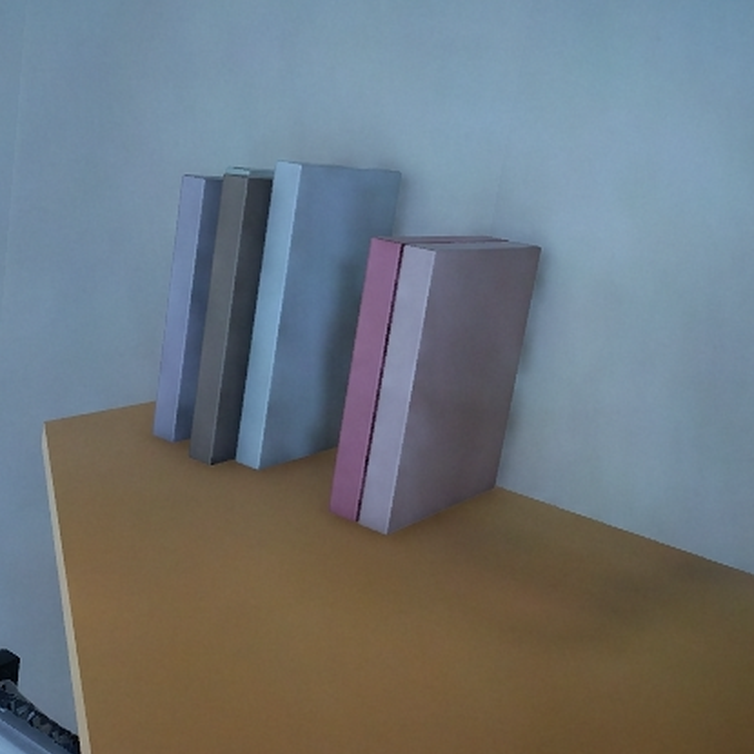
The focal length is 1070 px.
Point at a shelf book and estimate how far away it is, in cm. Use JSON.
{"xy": [444, 295], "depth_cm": 72.2}
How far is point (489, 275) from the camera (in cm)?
76.9
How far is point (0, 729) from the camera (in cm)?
68.7
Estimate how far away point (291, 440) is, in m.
0.867
